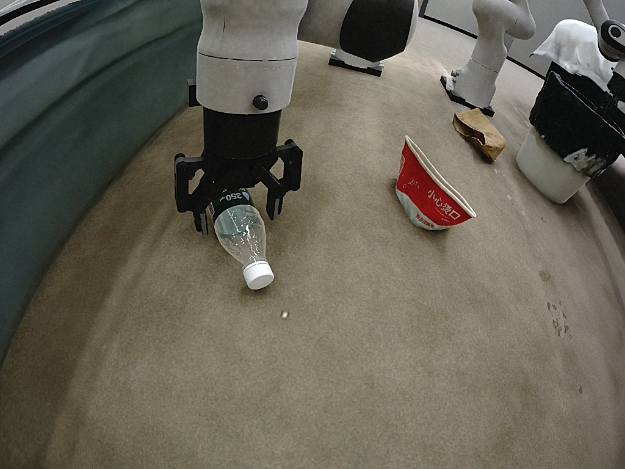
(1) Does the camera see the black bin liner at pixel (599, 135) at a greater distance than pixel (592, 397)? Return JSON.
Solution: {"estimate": true}
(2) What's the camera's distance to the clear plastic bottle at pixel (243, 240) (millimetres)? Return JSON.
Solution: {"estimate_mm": 316}
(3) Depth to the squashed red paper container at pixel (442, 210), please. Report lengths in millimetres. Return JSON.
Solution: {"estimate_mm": 403}
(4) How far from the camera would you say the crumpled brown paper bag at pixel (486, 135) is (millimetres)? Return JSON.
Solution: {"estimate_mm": 607}
